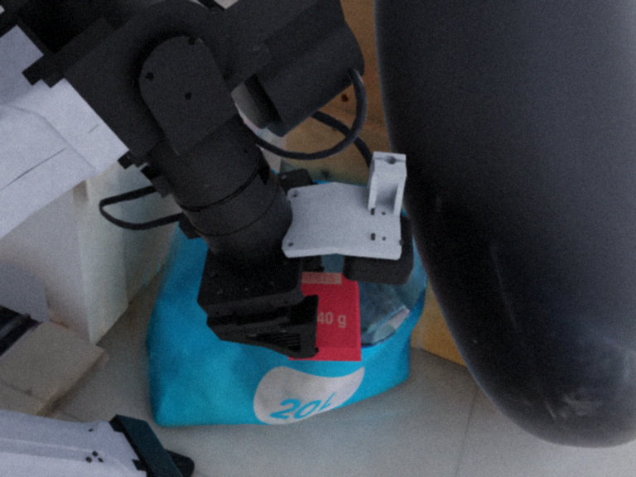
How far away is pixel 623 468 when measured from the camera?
767 mm

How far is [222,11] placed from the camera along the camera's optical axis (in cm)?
33.4

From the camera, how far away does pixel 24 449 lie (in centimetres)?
39.9

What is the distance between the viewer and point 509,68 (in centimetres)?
38.8

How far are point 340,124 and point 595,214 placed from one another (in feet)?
0.585

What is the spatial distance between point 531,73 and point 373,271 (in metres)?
0.151

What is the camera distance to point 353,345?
450mm

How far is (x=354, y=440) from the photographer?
73.7 centimetres

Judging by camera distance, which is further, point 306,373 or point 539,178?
point 306,373

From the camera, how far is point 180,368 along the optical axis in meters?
0.663

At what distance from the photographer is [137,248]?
31.14 inches

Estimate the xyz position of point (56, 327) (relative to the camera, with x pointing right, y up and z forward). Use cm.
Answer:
(-30.9, -10.5, 76.8)

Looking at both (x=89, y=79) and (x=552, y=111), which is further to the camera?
(x=552, y=111)

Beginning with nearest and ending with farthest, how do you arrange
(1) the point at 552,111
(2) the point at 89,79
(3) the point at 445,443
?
(2) the point at 89,79
(1) the point at 552,111
(3) the point at 445,443

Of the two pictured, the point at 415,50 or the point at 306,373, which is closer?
the point at 415,50

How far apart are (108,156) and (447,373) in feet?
2.104

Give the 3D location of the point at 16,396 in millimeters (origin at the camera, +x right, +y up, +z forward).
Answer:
(-323, -169, 695)

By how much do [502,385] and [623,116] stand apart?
0.223 metres

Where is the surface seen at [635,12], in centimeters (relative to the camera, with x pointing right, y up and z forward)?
(22.9, 16.3, 46.7)

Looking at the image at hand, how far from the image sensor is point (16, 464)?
39.0cm

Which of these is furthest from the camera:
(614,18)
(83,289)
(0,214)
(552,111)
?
(83,289)

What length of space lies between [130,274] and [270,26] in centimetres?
54.3
